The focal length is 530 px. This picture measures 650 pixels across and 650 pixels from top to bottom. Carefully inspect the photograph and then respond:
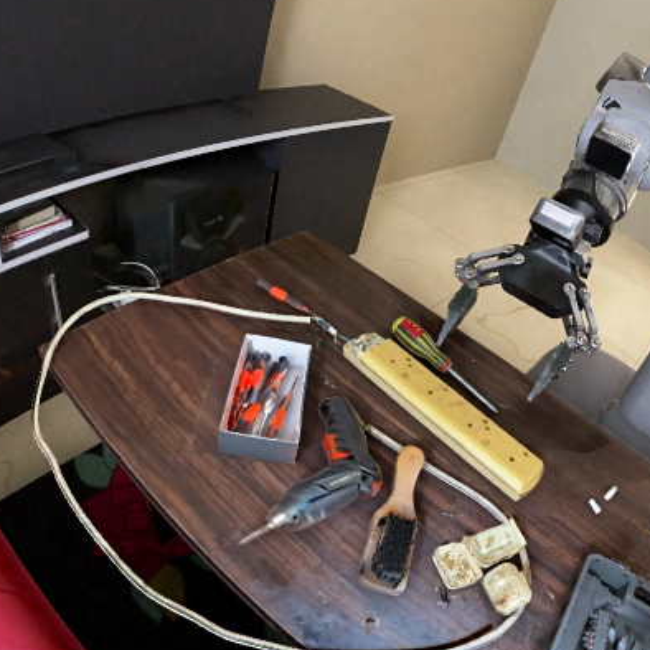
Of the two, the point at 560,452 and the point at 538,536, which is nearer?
the point at 538,536

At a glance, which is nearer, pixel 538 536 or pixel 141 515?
pixel 538 536

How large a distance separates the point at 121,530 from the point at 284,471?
1.844ft

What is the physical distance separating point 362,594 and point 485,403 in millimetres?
324

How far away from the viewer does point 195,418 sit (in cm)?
59.6

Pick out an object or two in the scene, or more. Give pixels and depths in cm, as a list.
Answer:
- cream plastic casing (457,558): 50.1 cm
- grey cordless screwdriver (310,494): 49.7 cm
- cream power cable (165,601): 44.3 cm
- yellow power strip (365,342): 72.9 cm

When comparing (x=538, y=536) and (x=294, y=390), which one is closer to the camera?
(x=538, y=536)

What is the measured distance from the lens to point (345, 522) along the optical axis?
1.715 ft

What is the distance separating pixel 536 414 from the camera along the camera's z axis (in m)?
0.683

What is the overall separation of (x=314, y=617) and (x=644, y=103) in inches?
26.73

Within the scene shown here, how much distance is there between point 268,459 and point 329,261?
409 mm

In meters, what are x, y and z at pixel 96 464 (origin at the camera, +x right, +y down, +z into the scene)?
(-0.493, 0.281, 1.026)

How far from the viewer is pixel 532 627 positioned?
0.444m

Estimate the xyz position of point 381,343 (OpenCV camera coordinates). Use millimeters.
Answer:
(76, 25, 701)

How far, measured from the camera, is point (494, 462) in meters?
0.577

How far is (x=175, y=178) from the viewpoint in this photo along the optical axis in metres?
1.149

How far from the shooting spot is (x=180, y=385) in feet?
2.066

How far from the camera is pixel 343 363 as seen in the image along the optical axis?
0.703 metres
